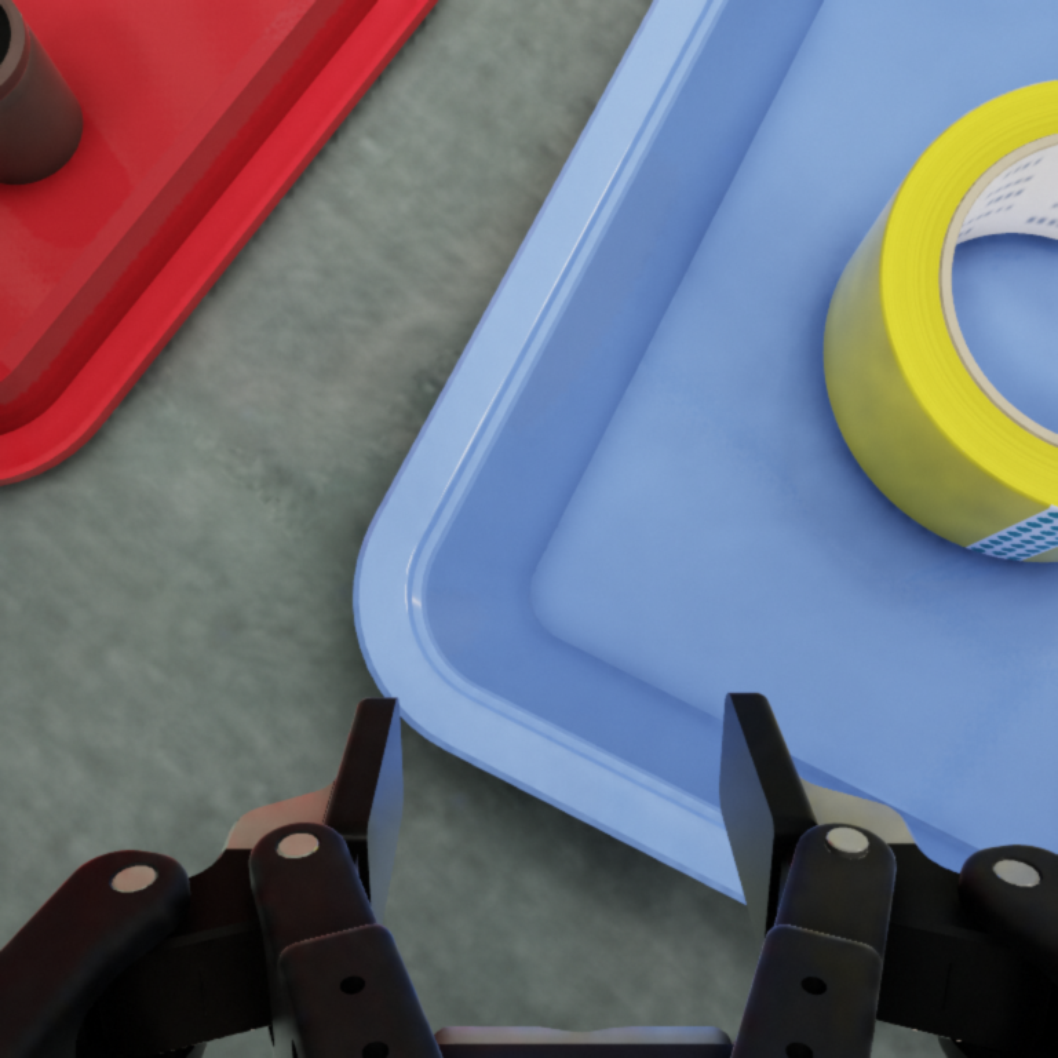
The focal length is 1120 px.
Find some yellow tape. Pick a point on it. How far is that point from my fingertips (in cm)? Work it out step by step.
Where the fingertips would meet: pixel (560, 737), depth ≈ 18.6 cm
Yellow tape: pixel (887, 386), depth ≈ 26.2 cm
Forward = object depth - fingertip depth = 26.2 - 18.6 = 7.6 cm
Right of the fingertips ≈ 7.9 cm
Down from the fingertips ≈ -6.8 cm
Total distance = √(forward² + right² + down²) = √(7.6² + 7.9² + (-6.8)²) = 12.9 cm
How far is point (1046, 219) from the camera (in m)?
0.30
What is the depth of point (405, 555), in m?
0.26
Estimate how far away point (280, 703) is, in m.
0.29
